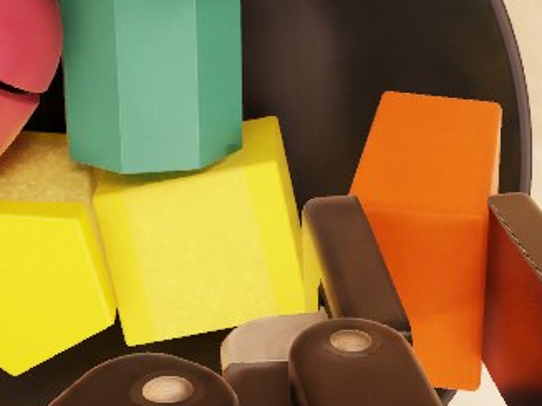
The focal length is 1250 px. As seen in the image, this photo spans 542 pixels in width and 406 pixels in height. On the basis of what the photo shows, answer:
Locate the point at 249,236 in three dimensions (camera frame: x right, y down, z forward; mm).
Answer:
(-4, 7, 259)

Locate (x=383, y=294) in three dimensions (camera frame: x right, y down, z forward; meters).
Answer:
(0.012, 0.010, 0.135)

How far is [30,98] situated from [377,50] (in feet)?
0.25

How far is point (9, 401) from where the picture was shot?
28.9 cm

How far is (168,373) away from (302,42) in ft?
0.58

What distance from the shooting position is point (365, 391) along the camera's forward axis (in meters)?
0.11

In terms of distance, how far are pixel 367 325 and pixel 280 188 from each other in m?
0.14

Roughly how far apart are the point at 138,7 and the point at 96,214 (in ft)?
0.15

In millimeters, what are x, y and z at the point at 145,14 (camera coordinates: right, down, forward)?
(-24, -37, 242)

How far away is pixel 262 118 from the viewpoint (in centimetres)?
28.6

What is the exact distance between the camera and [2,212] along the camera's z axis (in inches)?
9.74

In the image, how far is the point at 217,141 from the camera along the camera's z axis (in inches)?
10.17

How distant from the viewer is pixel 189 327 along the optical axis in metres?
0.26

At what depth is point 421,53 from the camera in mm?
260

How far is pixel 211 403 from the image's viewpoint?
4.32 inches

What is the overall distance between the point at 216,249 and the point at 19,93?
0.169ft

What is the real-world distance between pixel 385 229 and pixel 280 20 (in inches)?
5.15

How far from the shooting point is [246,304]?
262mm
